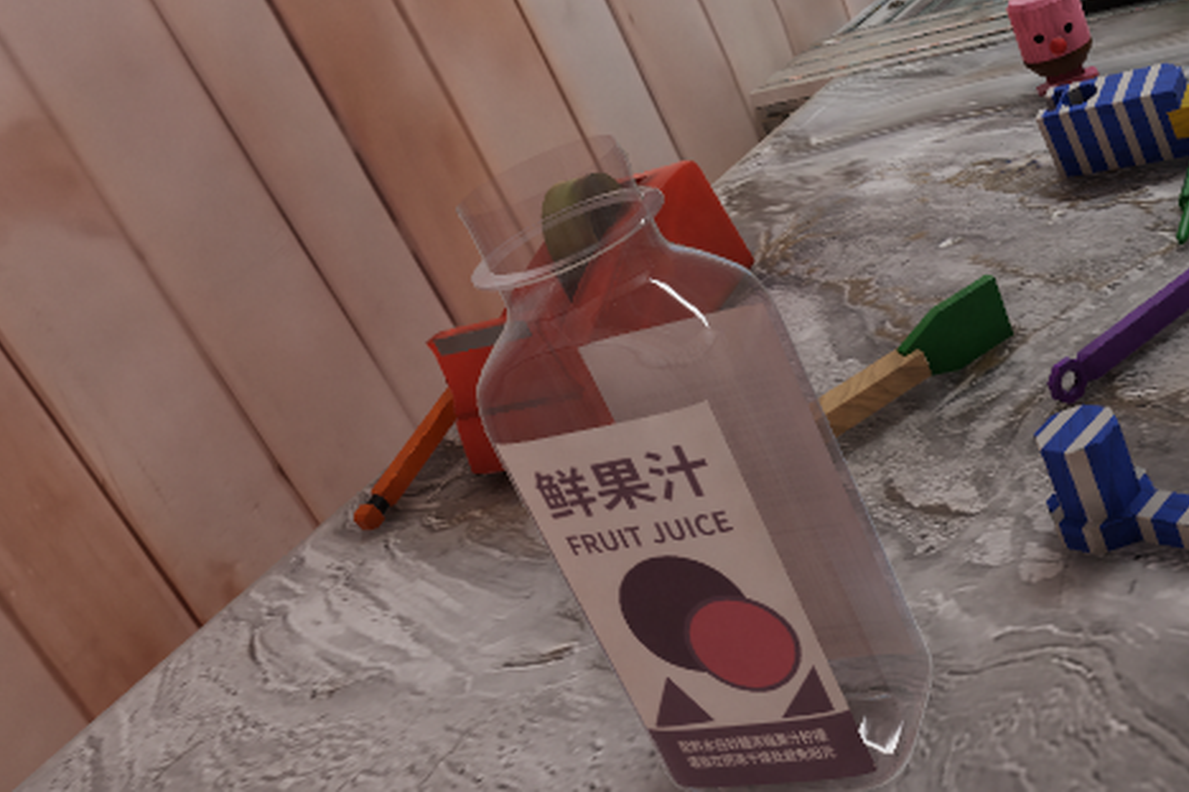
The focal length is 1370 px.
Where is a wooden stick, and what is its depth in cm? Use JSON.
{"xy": [920, 352], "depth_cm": 43.5}
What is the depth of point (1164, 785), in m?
0.27
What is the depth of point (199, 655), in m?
0.48
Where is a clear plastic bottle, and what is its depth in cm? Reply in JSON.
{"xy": [683, 477], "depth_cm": 26.2}
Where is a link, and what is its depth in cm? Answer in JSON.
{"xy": [1098, 365], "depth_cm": 40.3}
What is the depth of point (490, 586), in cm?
44.5
